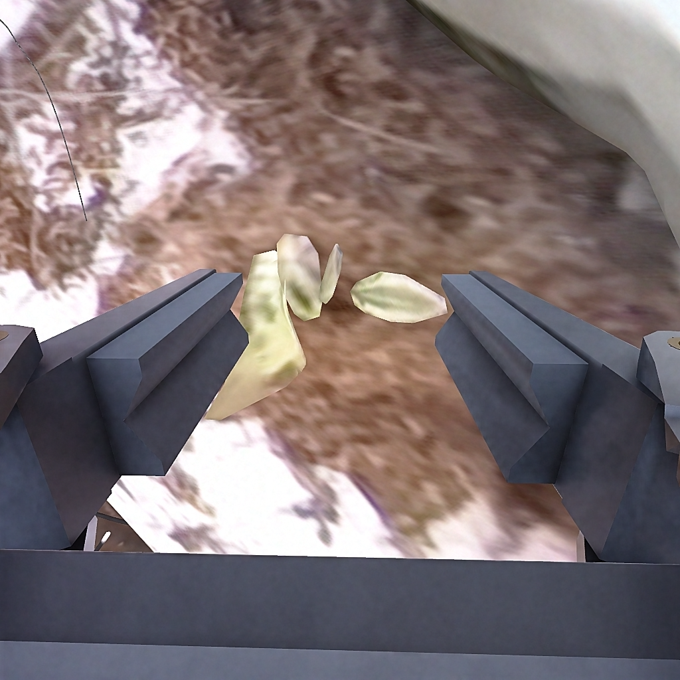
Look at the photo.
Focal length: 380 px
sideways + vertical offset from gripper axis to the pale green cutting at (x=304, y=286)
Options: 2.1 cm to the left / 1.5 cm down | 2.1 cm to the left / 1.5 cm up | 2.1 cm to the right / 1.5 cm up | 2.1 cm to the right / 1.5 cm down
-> 2.1 cm to the left / 1.5 cm down
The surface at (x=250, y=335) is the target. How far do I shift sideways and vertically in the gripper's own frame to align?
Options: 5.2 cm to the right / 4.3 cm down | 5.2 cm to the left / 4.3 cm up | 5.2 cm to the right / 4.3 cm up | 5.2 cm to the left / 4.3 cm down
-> 5.2 cm to the left / 4.3 cm down
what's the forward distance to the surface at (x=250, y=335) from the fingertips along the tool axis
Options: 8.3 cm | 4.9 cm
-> 8.3 cm
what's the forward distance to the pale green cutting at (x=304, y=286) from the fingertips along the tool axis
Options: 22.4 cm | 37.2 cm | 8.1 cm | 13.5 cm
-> 8.1 cm
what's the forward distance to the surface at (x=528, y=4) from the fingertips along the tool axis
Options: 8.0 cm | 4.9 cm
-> 4.9 cm
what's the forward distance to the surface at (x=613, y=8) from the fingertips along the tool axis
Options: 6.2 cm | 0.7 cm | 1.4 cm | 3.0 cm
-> 3.0 cm
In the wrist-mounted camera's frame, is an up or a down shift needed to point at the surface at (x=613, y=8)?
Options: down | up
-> up
